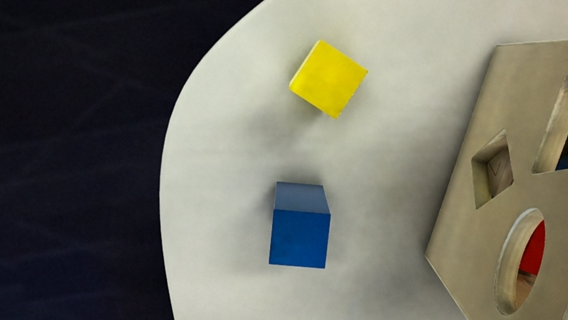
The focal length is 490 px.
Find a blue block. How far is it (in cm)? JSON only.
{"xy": [300, 242], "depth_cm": 25.1}
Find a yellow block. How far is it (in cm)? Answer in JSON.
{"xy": [320, 85], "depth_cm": 23.8}
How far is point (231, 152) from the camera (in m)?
0.30
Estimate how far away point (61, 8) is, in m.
1.01
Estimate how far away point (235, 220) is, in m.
0.31
